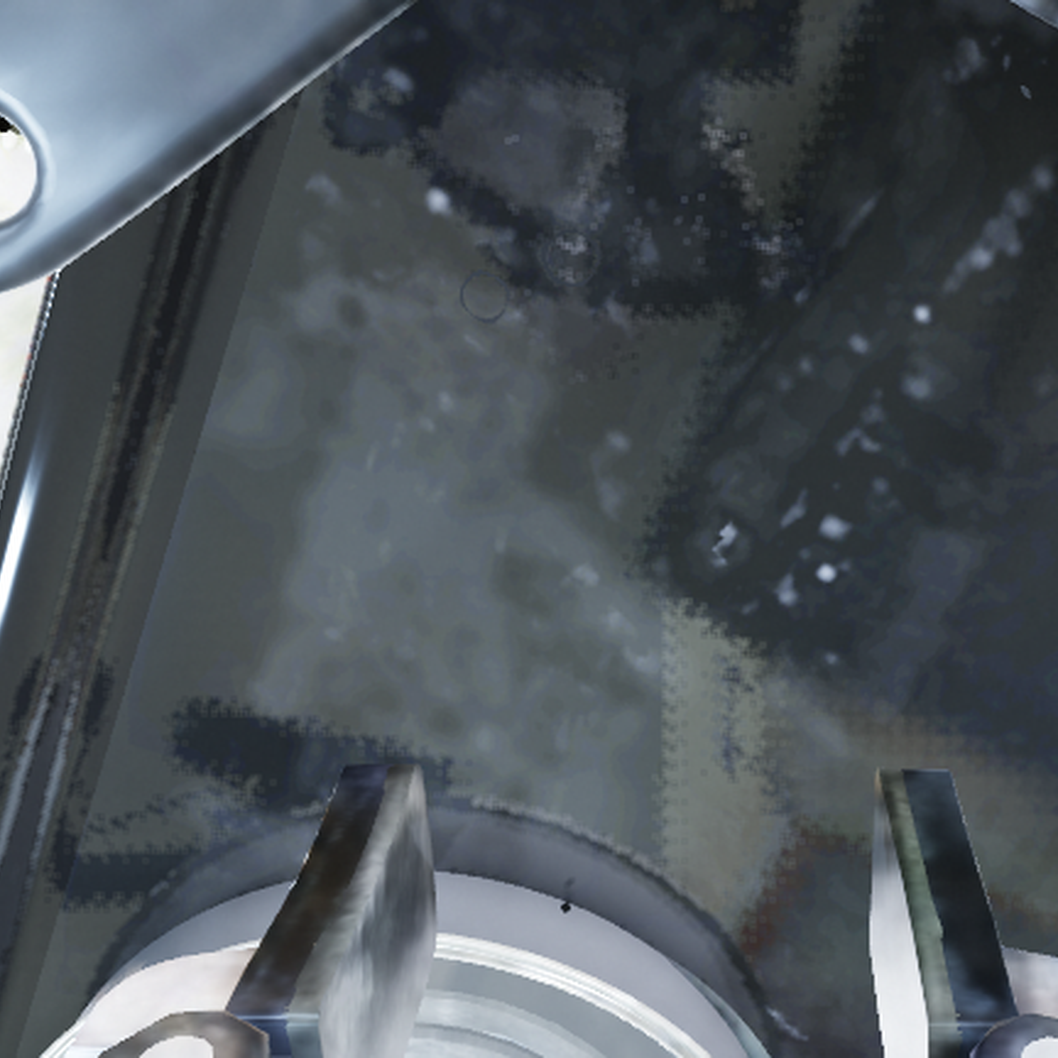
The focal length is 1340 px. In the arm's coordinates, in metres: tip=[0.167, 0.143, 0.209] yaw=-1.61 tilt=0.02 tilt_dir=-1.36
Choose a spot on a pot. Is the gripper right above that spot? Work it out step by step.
Pot: pixel (74, 89)
Spot straight below the gripper: (664, 412)
Gap right in the image ≈ -0.069 m
Gap up in the image ≈ 0.070 m
Image right, in the arm's axes = (cos(yaw), sin(yaw)) = (cos(-1.61), sin(-1.61)) = (-0.039, -0.999)
Image up, in the arm's axes = (-sin(yaw), cos(yaw)) = (0.999, -0.039)
Move = gap right × image right + gap up × image up = -0.069 × (-0.039, -0.999) + 0.070 × (0.999, -0.039) = (0.073, 0.066) m
Target = tip + move = (0.167, 0.143) + (0.073, 0.066) = (0.240, 0.209) m
Distance to move = √(0.073² + 0.066²) = 0.098 m
Lined up (within 0.02 m)? 0.098 ≥ 0.02, so no
